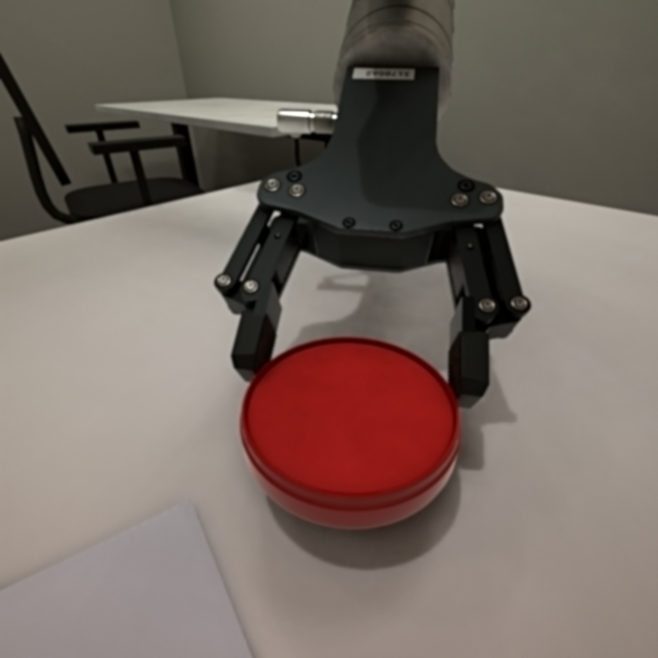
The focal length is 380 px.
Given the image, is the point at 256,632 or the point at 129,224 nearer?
the point at 256,632

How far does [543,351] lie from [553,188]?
135.7 cm

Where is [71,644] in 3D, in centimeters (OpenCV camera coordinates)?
(-6.1, 7.5, 9.0)

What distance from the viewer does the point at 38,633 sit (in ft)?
0.302

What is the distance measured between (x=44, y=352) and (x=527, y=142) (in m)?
1.495

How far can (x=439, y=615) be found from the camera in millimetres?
97

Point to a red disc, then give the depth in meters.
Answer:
(318, 459), 0.097 meters

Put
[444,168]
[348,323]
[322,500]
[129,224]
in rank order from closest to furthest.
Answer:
[322,500] < [444,168] < [348,323] < [129,224]

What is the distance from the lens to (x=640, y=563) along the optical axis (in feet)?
0.351

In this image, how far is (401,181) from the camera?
0.467 feet

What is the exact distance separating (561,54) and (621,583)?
1478 millimetres

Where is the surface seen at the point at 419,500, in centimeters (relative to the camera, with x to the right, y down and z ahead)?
(2.2, 4.2, 9.4)

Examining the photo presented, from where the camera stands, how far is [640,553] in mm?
109

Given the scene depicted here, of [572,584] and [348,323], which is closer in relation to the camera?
[572,584]

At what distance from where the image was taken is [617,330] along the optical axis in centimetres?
20.2

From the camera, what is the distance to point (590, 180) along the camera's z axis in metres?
1.201

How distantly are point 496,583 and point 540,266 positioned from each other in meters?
0.226

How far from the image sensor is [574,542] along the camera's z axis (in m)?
0.112
